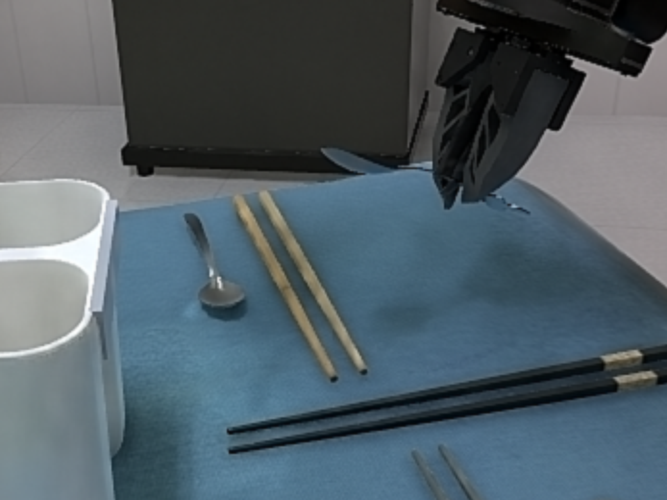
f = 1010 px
Question: What depth does the camera see the white double utensil holder seen at (37, 493) at?
1) 15 inches
2) 3 inches
3) 2 inches
4) 7 inches
Answer: 1)

Question: For this image, is the camera closer to the spot at pixel (404, 79) or not, when compared with the black chopstick seen at (448, 391)?
1) Yes
2) No
Answer: 2)

Question: What is the distance between the camera and the spot at pixel (631, 266)?
1) 53 inches
2) 38 inches
3) 27 inches
Answer: 3)

